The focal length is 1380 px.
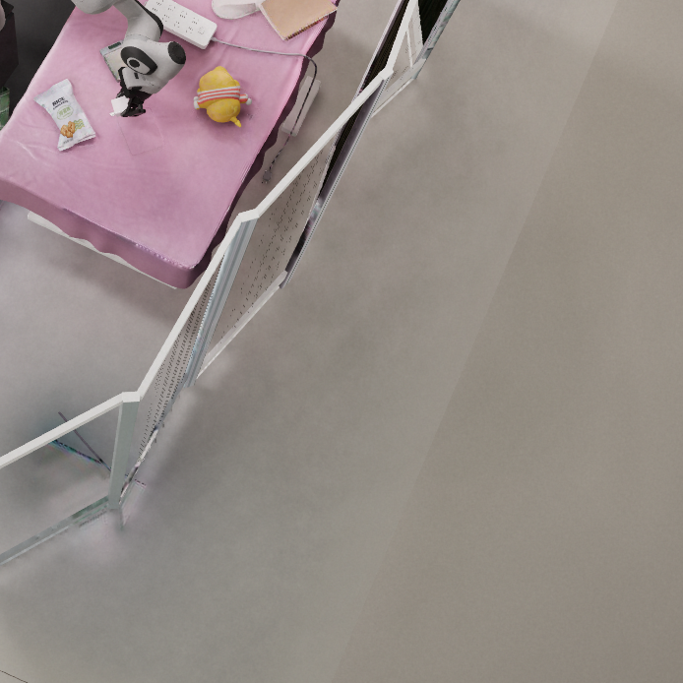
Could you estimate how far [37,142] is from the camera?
13.863 feet

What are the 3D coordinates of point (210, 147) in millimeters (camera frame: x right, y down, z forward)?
(-413, -610, 4324)

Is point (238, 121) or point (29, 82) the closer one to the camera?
point (238, 121)

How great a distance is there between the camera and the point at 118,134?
4279 mm

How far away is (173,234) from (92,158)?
0.345m

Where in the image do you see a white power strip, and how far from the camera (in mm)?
[201,37], 4380 mm

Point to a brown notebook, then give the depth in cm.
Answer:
(305, 10), 449.2 cm

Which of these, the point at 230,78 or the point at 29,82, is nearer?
the point at 230,78

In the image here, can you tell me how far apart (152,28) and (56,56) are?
476 millimetres

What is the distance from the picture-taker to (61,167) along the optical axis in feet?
13.841

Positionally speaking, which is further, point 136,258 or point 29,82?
point 29,82

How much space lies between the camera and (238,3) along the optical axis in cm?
443.1

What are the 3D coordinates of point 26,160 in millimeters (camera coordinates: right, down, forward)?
(-963, -551, 4204)

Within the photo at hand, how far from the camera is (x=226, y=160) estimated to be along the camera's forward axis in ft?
14.180

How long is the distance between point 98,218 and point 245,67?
698 millimetres

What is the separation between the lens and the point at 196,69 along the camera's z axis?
438.1 cm

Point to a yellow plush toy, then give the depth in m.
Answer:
[218,91], 4.269 m

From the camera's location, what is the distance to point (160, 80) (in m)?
4.021

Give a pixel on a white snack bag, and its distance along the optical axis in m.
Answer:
(55, 101), 4.235 m

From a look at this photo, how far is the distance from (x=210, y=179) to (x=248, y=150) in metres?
0.160

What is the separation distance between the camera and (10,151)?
13.788 ft
